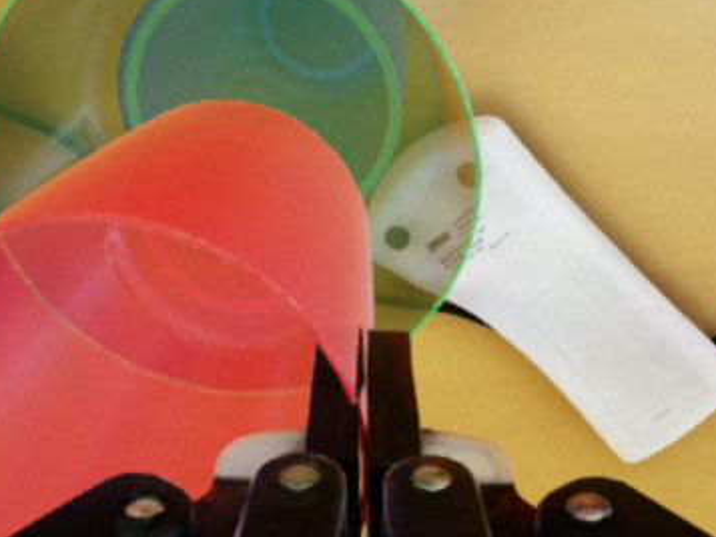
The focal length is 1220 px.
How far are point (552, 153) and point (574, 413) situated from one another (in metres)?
0.101

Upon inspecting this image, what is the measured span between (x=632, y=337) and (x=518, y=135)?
2.99 inches

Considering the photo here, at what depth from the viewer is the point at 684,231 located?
406 millimetres

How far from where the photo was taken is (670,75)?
0.384 metres

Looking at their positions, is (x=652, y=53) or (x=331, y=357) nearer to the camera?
(x=331, y=357)

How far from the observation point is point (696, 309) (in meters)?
0.417

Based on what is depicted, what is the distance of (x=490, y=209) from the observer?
0.383m

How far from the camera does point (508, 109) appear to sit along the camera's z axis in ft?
1.307

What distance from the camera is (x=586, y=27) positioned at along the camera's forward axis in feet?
1.253

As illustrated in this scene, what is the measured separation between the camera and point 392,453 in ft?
0.519

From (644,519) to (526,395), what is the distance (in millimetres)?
305

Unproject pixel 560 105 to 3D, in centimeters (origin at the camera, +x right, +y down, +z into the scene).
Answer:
(6.5, -5.3, 39.4)

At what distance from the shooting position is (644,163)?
398 millimetres

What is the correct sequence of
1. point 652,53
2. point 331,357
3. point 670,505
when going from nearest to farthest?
point 331,357
point 652,53
point 670,505

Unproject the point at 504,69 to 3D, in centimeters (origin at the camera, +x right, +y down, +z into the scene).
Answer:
(4.7, -6.4, 39.3)

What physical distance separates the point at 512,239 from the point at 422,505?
0.250 meters

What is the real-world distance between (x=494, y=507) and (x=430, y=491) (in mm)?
11

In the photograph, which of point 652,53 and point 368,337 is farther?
point 652,53

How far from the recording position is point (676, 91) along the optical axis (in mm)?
386

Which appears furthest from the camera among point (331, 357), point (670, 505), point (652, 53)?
point (670, 505)

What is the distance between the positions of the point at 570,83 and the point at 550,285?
0.066m

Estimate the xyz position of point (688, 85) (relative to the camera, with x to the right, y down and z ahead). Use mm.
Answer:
(104, -58, 384)
